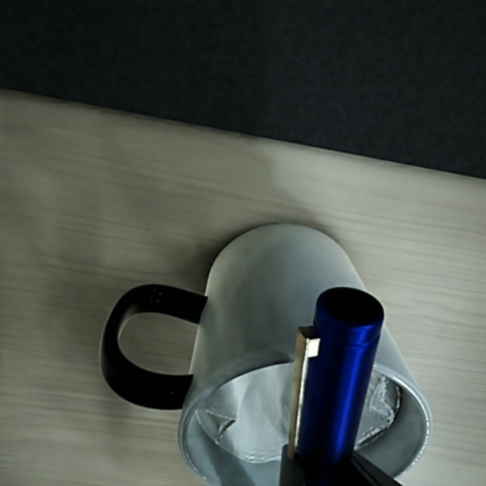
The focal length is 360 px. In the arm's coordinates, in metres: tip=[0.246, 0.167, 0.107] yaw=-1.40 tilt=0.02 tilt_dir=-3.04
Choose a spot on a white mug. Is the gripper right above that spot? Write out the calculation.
White mug: at (243, 315)
Going straight down, the gripper lands at: (289, 324)
Offset right in the image ≈ -0.019 m
Offset up in the image ≈ 0.023 m
Image right, in the arm's axes = (cos(yaw), sin(yaw)) = (cos(-1.40), sin(-1.40)) = (0.170, -0.985)
Image up, in the arm's axes = (-sin(yaw), cos(yaw)) = (0.985, 0.170)
Move = offset right × image right + offset up × image up = -0.019 × (0.170, -0.985) + 0.023 × (0.985, 0.170) = (0.019, 0.023) m
Goal = tip + move = (0.246, 0.167) + (0.019, 0.023) = (0.265, 0.190) m
Length of the move = √(0.019² + 0.023²) = 0.030 m
Lined up (within 0.02 m)? 0.030 ≥ 0.02, so no
